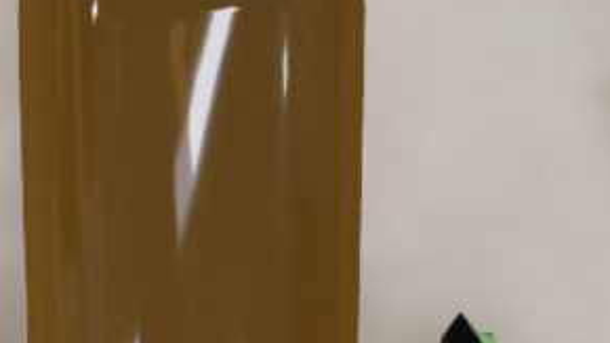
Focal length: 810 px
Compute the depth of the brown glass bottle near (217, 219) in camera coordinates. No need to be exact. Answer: about 10 centimeters
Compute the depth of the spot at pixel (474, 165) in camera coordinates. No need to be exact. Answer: about 16 centimeters
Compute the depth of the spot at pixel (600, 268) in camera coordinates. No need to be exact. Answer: about 17 centimeters
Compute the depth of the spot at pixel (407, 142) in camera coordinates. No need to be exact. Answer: about 16 centimeters
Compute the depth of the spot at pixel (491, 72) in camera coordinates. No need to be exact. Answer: about 16 centimeters
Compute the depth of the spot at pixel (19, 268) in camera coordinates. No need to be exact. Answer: about 16 centimeters
